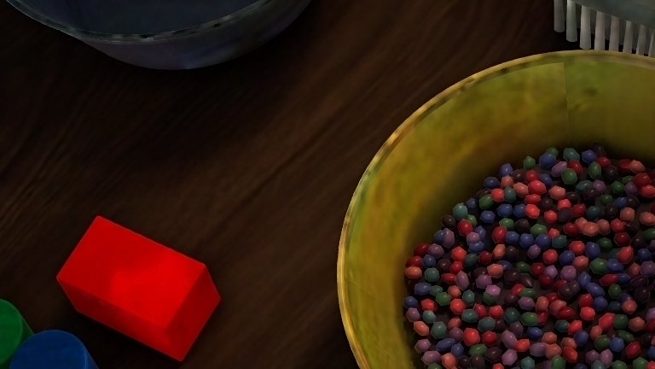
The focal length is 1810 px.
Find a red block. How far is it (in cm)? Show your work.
Pixel: (130, 297)
Opposite edges: (71, 254), (207, 320)
Span in pixels = sqrt((207 - 71)^2 + (320 - 254)^2) = 151 px
Real span: about 6.0 cm
Depth = focal length * real span / span in pixels = 1810 * 6.0 / 151 = 71.9 cm
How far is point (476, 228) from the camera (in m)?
0.69
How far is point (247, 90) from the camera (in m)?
0.78
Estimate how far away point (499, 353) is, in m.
0.67
